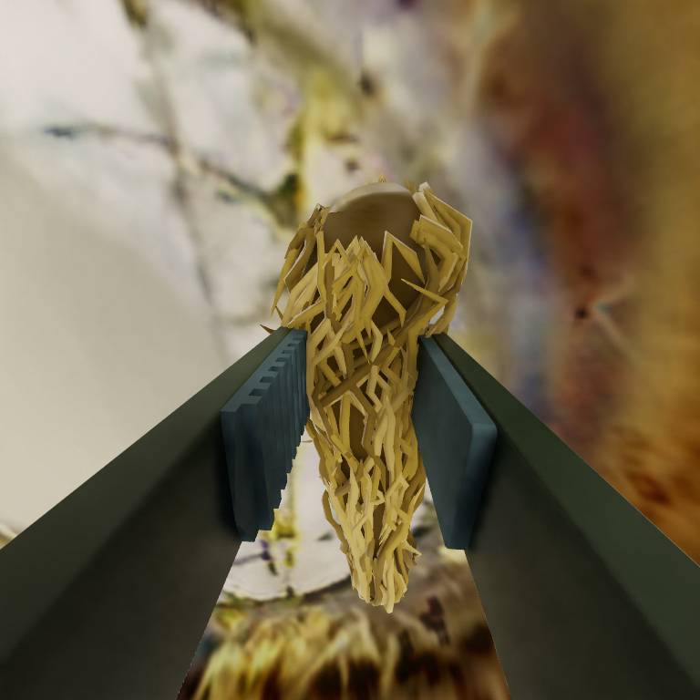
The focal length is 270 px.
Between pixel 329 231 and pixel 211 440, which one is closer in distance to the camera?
pixel 211 440

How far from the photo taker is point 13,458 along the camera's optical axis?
113 millimetres

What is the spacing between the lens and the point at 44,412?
0.103 m

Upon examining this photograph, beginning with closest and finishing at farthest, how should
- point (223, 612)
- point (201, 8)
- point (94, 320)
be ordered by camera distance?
point (201, 8), point (94, 320), point (223, 612)

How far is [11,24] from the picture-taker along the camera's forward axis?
63 millimetres

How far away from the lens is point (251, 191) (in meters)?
0.074

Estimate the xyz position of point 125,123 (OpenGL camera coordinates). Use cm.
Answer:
(-5.7, 5.8, -6.9)

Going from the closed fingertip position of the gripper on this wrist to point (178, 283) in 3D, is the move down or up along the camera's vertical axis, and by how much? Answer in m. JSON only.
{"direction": "up", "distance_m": 0.024}

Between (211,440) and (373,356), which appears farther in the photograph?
(373,356)

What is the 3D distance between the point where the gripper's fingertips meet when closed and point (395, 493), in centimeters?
4.1

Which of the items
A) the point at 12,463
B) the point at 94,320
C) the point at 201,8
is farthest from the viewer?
the point at 12,463

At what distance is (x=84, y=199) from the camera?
7.6 cm

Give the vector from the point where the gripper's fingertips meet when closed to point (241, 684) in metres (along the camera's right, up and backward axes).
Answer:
(-0.058, -0.166, -0.057)

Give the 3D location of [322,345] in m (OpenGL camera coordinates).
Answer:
(-0.007, 0.001, -0.069)

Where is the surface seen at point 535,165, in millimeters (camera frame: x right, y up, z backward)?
(43, 43, -63)

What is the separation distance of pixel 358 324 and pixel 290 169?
0.152 ft

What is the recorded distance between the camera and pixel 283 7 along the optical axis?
2.34 inches

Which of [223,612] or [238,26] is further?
[223,612]

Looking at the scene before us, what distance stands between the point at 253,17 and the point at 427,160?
0.162 feet

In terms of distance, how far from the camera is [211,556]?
0.110 ft

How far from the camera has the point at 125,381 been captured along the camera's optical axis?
0.097 metres

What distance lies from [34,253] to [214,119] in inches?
2.72

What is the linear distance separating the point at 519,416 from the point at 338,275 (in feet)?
0.144

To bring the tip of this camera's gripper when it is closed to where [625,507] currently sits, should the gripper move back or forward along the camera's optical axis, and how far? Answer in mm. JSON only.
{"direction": "back", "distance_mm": 58}

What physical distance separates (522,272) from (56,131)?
129mm

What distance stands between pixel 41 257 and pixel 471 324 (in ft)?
0.434

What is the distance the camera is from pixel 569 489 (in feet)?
0.079
